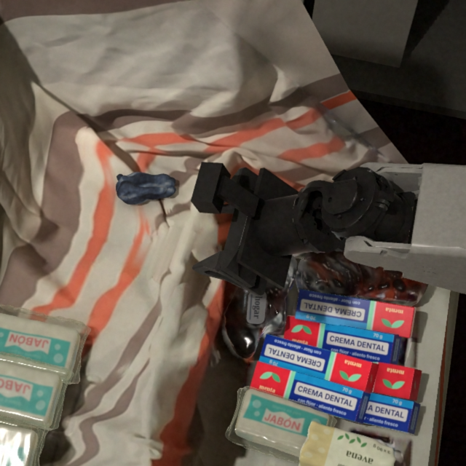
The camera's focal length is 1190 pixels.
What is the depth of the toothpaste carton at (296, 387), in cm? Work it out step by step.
Physical span ≈ 14.5 cm
Opposite edges: (253, 375), (366, 408)
Span in pixels = √((366 − 253)² + (408 − 375)²) = 118 px
Distance from the camera = focal length × physical span ÷ span in pixels = 1190 × 14.5 ÷ 118 = 146.2 cm
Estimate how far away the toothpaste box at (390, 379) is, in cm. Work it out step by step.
Physical span ≈ 5.3 cm
Opposite edges: (375, 377), (419, 385)
Span in pixels = √((419 − 375)² + (385 − 377)²) = 45 px
Distance from the camera = focal length × physical span ÷ span in pixels = 1190 × 5.3 ÷ 45 = 140.2 cm
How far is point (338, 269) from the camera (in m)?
1.46
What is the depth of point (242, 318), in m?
1.45
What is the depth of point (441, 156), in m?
2.28
